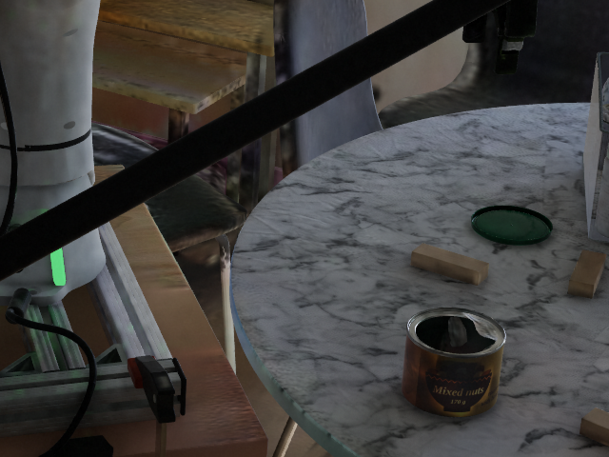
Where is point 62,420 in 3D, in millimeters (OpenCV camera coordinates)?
(-204, 162, 1395)

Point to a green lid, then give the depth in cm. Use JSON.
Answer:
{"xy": [503, 228], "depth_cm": 174.7}

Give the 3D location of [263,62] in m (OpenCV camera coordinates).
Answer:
(-0.079, -0.318, 3.164)

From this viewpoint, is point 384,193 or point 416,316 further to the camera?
point 384,193

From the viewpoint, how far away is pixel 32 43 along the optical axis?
4.714 feet

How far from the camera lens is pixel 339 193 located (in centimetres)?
181.0

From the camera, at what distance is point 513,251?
67.13 inches

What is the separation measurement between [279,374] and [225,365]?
81 millimetres

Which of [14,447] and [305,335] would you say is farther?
[305,335]

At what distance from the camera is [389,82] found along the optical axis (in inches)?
129.62

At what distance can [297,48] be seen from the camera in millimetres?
2243

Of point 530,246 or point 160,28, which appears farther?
point 160,28

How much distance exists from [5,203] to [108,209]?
23.71 inches

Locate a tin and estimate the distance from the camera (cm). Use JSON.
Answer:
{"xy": [439, 380], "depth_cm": 139.2}

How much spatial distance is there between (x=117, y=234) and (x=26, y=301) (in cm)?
27.4

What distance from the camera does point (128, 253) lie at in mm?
1710

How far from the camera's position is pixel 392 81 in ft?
10.79

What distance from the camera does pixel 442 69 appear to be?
3229 millimetres

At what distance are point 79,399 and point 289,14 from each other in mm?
959
